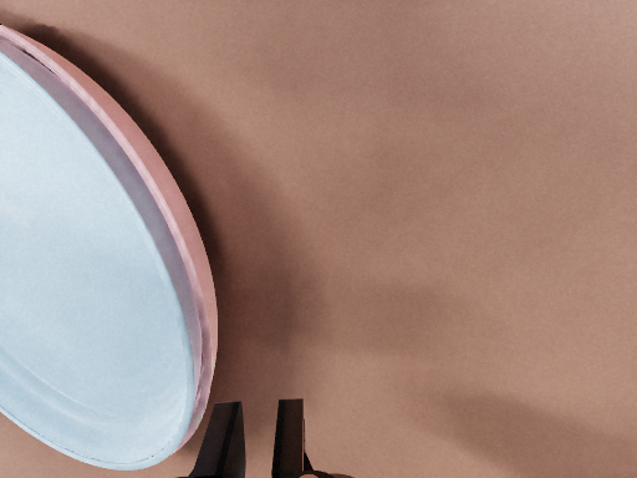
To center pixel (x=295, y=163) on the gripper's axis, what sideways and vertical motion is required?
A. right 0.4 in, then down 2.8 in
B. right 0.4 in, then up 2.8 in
B
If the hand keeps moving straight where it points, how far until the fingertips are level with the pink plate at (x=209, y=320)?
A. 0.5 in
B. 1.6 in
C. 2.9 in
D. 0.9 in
B
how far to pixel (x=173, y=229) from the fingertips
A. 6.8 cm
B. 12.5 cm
A
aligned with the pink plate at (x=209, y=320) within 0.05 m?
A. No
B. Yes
B
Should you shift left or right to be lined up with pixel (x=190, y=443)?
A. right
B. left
B
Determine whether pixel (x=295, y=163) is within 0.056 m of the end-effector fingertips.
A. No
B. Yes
A
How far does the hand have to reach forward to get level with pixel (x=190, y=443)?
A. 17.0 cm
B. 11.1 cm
B
